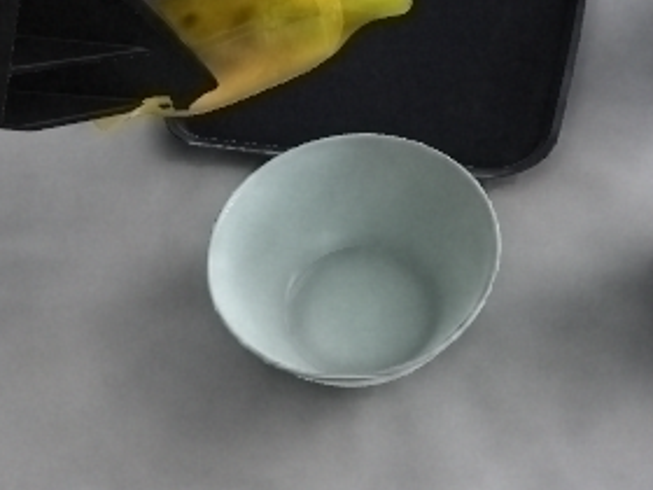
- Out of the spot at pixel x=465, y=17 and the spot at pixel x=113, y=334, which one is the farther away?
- The spot at pixel x=465, y=17
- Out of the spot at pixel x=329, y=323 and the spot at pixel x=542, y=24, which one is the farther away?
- The spot at pixel x=542, y=24
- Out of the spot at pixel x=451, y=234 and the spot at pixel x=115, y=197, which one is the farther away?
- The spot at pixel x=115, y=197
